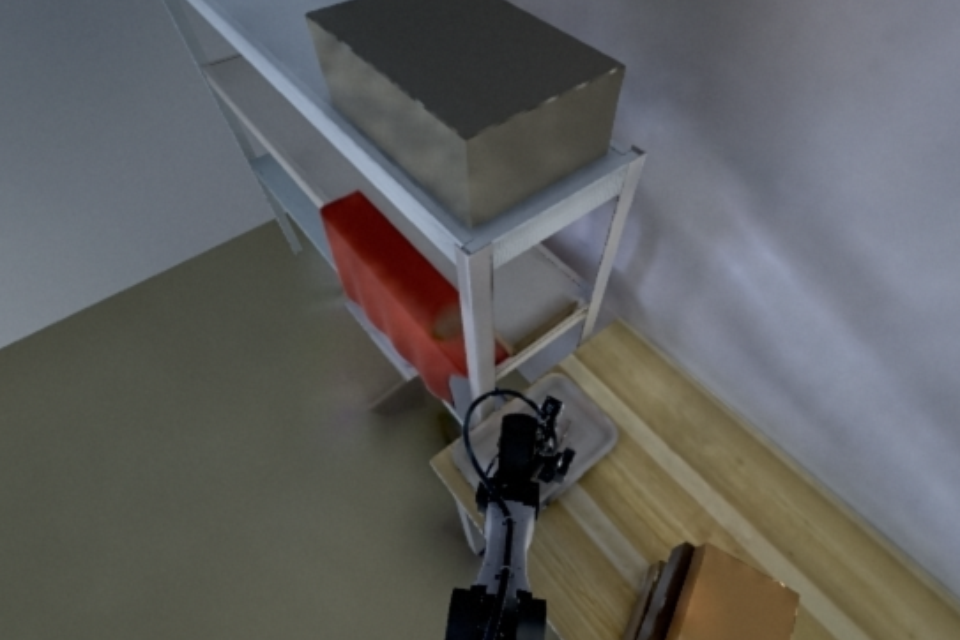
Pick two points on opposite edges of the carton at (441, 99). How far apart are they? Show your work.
Actual span ≈ 29.6 cm
Edge pixels: (390, 155), (523, 10)
Span in pixels = √((523 − 390)² + (155 − 10)²) = 197 px
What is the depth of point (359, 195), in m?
1.177
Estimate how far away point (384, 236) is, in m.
1.099
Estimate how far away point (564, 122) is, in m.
0.618
